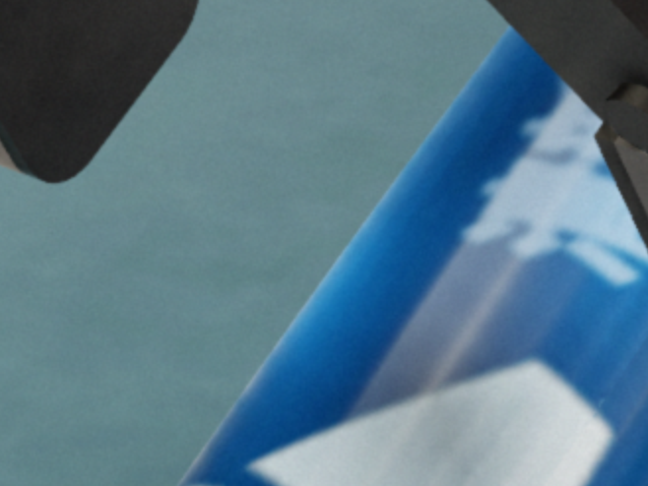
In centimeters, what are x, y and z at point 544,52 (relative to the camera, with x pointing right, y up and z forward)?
(1.4, 1.2, 34.1)

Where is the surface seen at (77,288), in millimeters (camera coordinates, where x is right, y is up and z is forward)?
(-25, -5, 562)

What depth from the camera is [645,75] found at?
0.34 meters

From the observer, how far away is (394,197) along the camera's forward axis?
1.348ft

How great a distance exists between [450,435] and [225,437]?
19mm

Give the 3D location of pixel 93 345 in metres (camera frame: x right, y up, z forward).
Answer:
(-0.023, -0.010, 0.552)

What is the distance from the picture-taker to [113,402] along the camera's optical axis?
0.54 meters

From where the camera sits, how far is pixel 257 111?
595 millimetres

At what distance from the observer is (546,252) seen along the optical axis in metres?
0.40

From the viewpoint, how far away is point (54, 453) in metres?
0.53

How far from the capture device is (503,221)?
402 mm

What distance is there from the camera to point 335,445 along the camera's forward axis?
396 millimetres

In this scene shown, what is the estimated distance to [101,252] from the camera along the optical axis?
1.866ft

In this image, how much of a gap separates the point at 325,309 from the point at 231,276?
0.16 m
